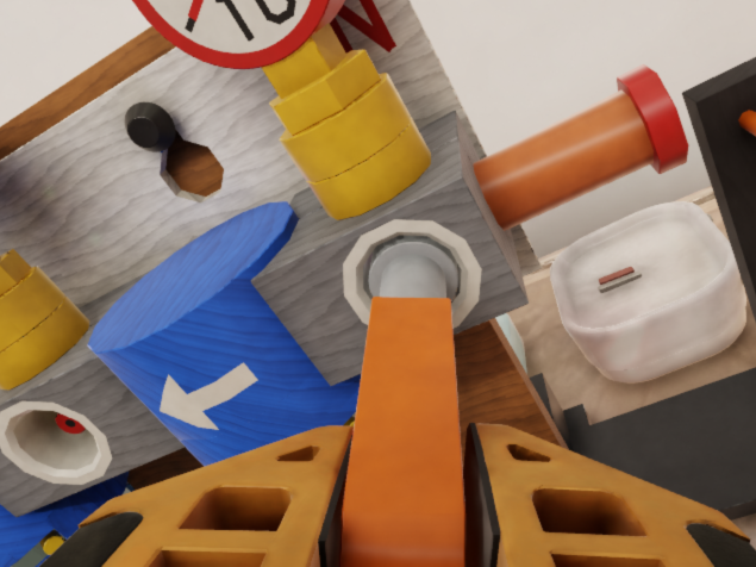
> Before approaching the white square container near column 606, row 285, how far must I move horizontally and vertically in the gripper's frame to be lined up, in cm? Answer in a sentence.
Go 9.5 cm to the right and 8.3 cm down.
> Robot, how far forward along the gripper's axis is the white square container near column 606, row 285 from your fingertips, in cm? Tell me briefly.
Estimated 19.7 cm.
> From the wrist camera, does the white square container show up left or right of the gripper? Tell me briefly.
Looks like right.
